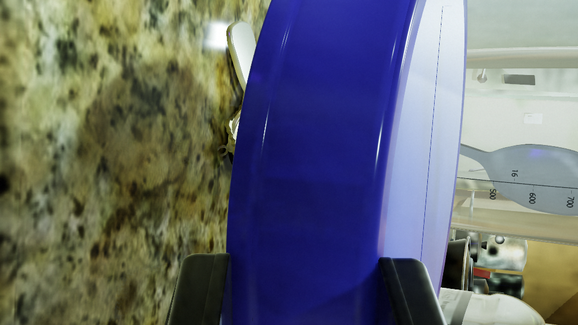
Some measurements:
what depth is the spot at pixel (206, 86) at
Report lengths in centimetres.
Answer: About 28.6 cm.
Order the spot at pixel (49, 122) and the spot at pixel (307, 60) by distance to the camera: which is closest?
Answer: The spot at pixel (307, 60) sits closer.
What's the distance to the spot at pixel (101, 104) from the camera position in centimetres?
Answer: The depth is 21.5 cm.
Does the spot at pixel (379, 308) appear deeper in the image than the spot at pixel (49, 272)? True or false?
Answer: false
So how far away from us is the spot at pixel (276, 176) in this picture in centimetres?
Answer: 10.1 cm from the camera.
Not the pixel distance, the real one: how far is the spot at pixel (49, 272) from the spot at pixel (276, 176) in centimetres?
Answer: I'd say 12.1 cm.
